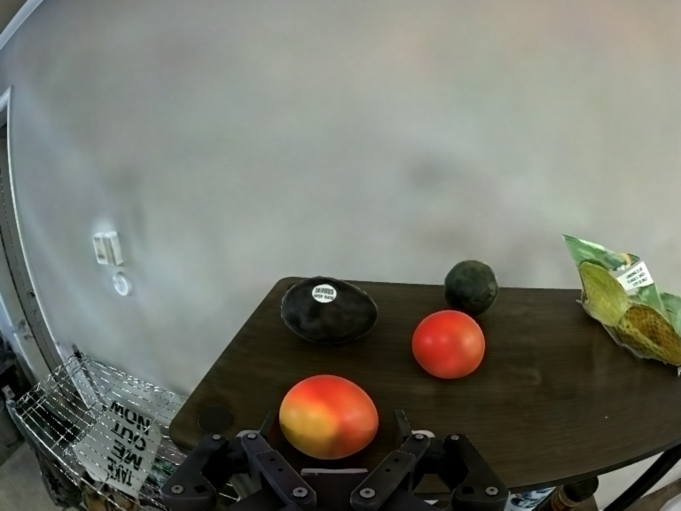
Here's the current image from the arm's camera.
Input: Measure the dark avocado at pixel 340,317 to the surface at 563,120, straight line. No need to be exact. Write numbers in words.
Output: Forty-nine centimetres
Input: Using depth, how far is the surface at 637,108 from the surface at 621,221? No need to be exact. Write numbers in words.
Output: Twenty-three centimetres
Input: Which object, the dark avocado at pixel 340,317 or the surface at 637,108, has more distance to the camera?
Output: The surface at 637,108
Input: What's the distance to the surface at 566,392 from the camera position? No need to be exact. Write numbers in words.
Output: Twenty centimetres
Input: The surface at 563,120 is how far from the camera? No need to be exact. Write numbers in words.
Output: Thirty-nine centimetres
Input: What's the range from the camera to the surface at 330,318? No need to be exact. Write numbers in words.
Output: Twenty-six centimetres
